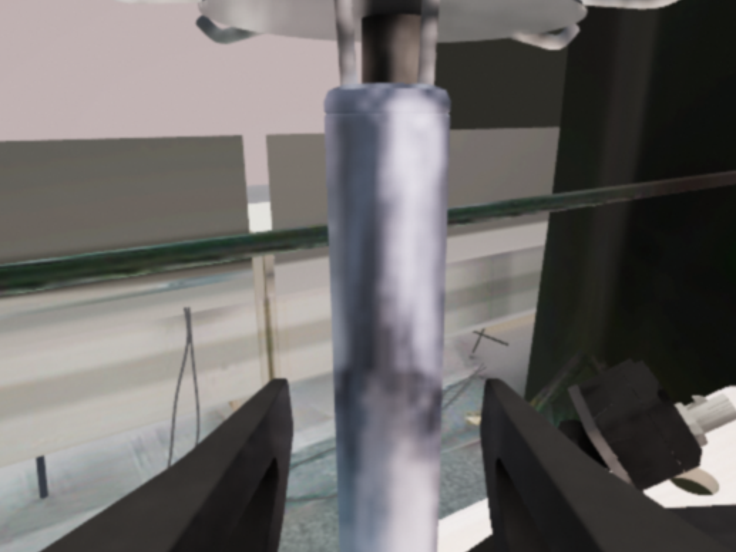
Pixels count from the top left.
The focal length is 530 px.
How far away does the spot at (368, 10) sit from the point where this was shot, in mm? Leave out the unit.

118

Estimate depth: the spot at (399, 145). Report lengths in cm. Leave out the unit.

7.7

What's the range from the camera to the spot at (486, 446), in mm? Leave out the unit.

100

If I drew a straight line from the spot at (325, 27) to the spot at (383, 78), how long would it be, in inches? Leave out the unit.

1.2

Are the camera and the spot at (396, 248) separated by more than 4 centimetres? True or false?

True.

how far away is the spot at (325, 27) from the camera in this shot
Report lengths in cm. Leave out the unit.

14.4

